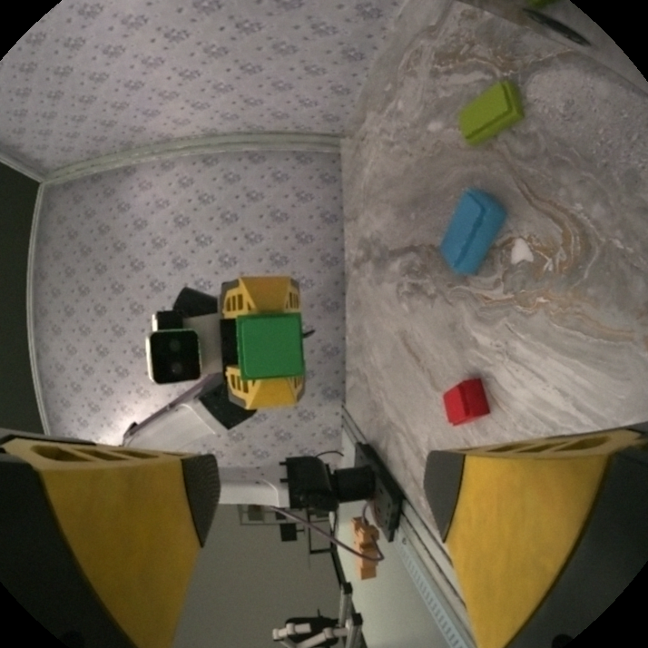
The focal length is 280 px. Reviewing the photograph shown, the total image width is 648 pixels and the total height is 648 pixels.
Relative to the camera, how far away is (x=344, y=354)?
0.731 m

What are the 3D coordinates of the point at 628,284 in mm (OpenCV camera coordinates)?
(150, -19, 79)

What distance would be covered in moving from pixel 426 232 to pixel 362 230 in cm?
24.6

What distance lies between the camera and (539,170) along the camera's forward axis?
0.126m

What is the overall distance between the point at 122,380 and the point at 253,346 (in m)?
0.748

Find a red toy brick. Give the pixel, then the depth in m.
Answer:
(460, 411), 0.197 m

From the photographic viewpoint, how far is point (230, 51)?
1.074ft

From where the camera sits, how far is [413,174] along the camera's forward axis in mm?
300

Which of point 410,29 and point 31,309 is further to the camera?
point 31,309

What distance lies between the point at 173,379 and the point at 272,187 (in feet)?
2.061

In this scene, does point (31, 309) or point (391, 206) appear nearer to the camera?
point (391, 206)

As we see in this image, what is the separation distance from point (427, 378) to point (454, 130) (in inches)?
10.33

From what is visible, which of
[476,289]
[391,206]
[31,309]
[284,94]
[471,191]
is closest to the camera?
[471,191]

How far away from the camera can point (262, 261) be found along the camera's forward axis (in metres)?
0.683

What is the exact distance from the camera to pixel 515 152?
0.142 metres

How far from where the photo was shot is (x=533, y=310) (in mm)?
151

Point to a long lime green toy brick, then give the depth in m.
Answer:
(485,122), 0.147 m

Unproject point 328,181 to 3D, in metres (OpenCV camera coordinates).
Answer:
(0.015, -0.384, 0.698)

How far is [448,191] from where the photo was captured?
0.772 ft
